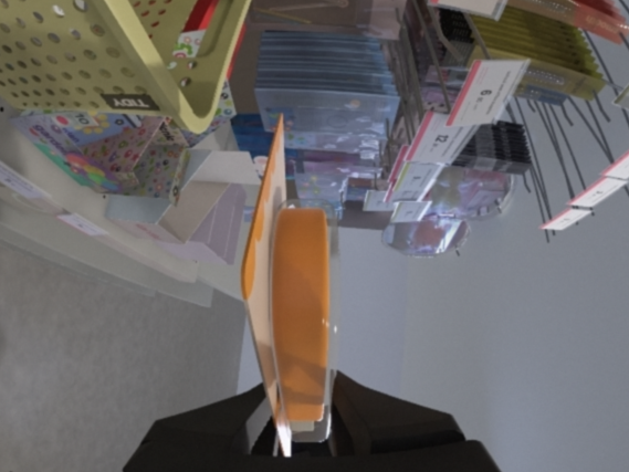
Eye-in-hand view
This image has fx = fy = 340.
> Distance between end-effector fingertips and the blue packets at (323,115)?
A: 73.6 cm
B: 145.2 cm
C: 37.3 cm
C: 37.3 cm
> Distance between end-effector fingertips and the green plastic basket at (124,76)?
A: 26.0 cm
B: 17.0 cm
B: 17.0 cm
